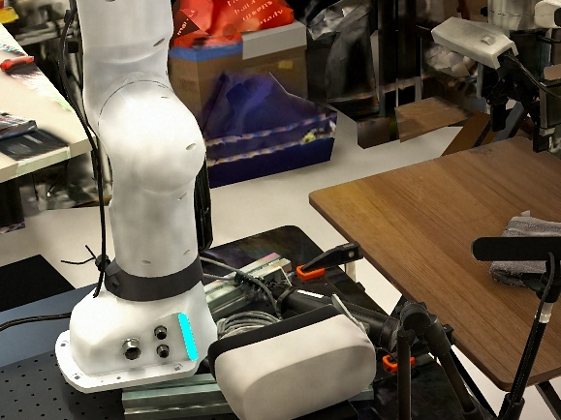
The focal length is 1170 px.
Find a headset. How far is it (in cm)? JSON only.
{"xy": [296, 370], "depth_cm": 138.9}
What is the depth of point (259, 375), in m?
1.375
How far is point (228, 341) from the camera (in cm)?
144.1
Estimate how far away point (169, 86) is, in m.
1.456
